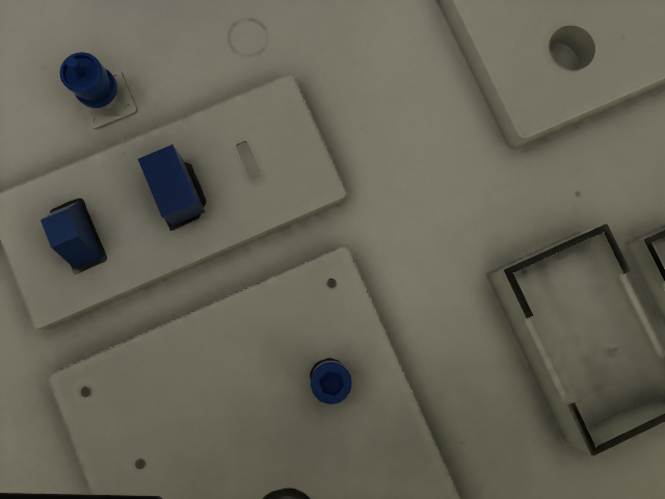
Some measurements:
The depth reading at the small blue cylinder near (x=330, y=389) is 19.0 centimeters.
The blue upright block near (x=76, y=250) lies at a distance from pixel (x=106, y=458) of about 7.0 centimeters.
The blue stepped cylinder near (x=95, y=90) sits 19.8 centimeters from the camera.
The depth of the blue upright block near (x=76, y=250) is 19.6 centimeters.
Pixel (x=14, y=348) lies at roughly 21.0 centimeters from the camera.
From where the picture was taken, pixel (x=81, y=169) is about 20.9 centimeters away.
